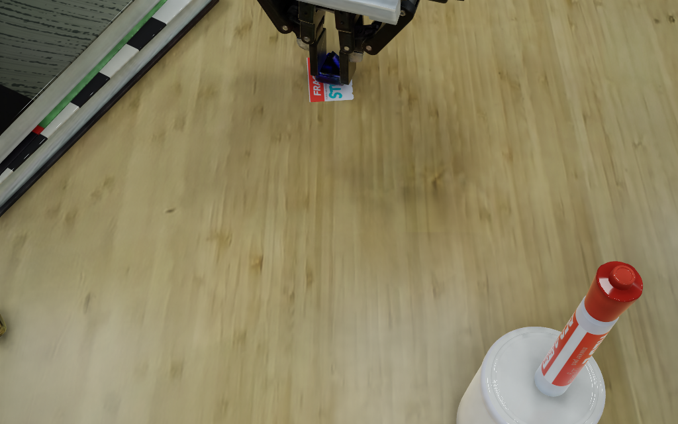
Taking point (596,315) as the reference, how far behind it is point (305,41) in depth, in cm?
~27.0 centimetres
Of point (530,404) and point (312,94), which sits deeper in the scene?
Point (312,94)
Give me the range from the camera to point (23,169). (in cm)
~55.2 centimetres
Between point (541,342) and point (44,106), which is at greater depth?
Point (44,106)
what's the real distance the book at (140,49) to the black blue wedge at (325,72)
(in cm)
~15.3 centimetres
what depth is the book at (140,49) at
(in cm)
~60.0 centimetres
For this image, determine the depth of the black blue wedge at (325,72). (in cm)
~60.2 centimetres
